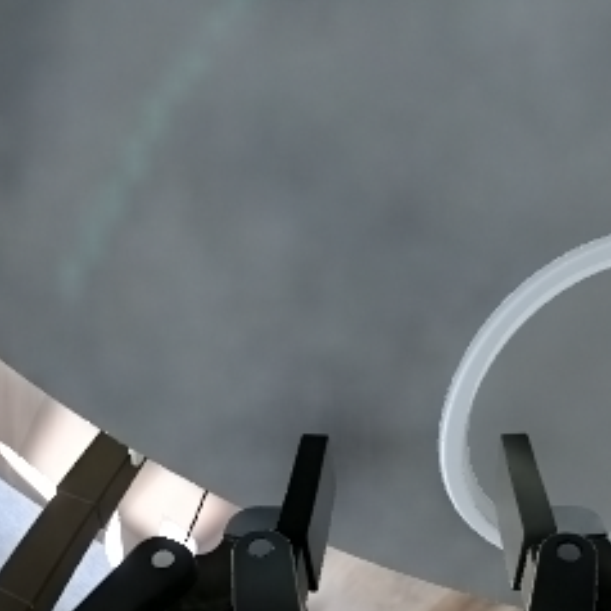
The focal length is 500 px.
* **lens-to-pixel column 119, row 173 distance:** 127 mm.
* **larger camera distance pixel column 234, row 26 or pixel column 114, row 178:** Pixel column 114, row 178.
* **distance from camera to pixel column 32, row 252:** 143 mm.
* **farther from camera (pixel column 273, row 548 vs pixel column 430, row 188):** Pixel column 430, row 188.
